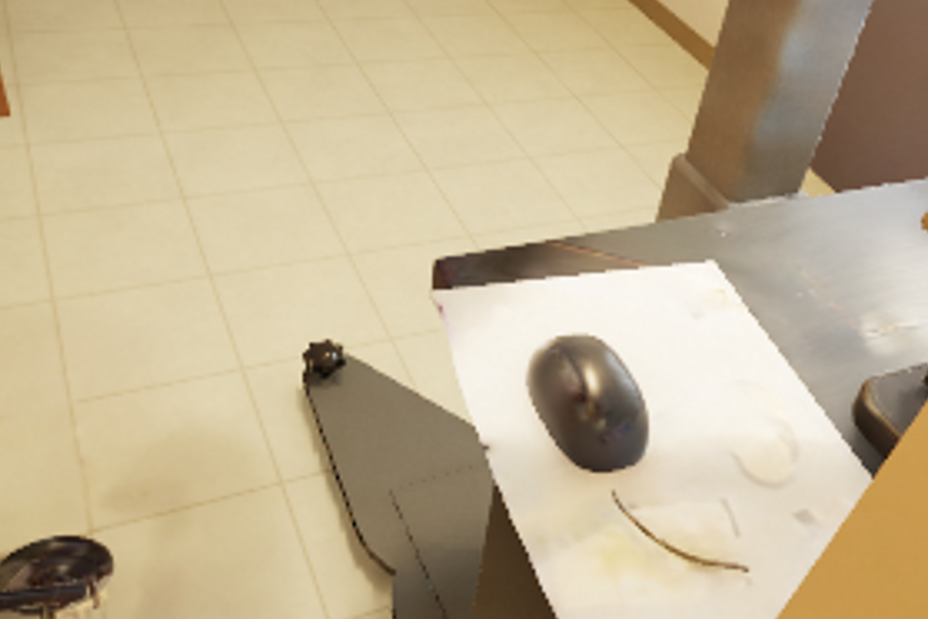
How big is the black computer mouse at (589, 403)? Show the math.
True size ≈ 8.6 cm
Opposite edges: (556, 336), (622, 468)
Apparent size = √((622 - 556)² + (468 - 336)²) = 148 px
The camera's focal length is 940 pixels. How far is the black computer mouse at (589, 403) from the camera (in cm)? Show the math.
Distance = focal length · true size / apparent size = 940 · 8.6 / 148 = 54.6 cm
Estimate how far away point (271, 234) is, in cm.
181.9
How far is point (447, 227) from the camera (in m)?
1.934
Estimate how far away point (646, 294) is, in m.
0.632
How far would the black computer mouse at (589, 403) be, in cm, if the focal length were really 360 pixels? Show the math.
Distance = focal length · true size / apparent size = 360 · 8.6 / 148 = 20.9 cm
